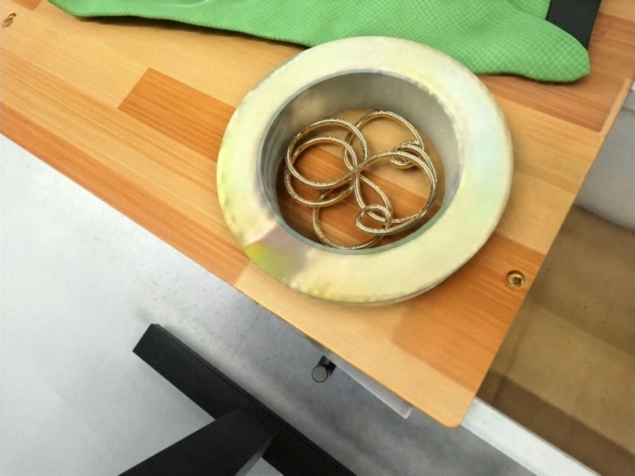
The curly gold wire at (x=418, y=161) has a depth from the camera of 14.1 centimetres.
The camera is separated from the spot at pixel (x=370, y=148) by 15.8 centimetres.
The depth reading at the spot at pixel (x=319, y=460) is 60.2 centimetres.
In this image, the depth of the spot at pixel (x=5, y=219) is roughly 90.5 centimetres.
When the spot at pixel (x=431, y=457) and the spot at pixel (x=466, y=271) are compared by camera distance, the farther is the spot at pixel (x=431, y=457).
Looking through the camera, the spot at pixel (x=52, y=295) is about 82.1 centimetres away.
